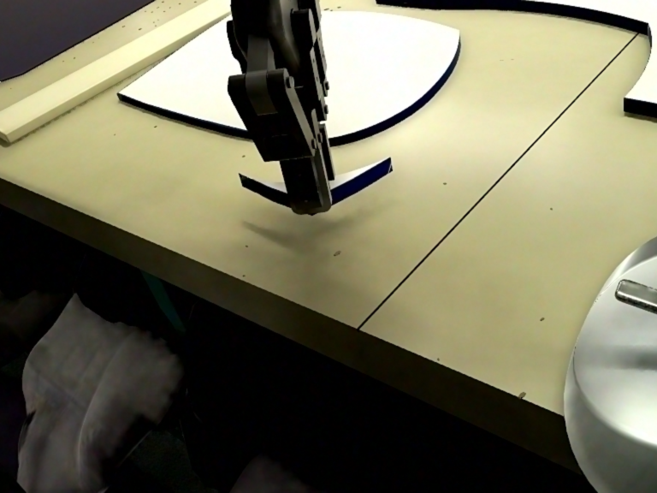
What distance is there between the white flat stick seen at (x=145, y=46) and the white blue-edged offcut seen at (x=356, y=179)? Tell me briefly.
Estimated: 372 mm.
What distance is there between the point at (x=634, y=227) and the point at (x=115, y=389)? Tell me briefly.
Estimated: 605 mm.
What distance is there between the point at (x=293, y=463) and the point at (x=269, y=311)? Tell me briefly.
Estimated: 581 mm.
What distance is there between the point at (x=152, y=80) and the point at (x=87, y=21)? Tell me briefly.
Estimated: 242 mm.
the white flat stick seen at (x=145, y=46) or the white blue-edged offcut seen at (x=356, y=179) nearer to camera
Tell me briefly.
The white blue-edged offcut is closer.
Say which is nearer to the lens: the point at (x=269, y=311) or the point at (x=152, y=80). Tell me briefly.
Going with the point at (x=269, y=311).
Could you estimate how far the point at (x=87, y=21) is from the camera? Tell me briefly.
Close to 830 mm.
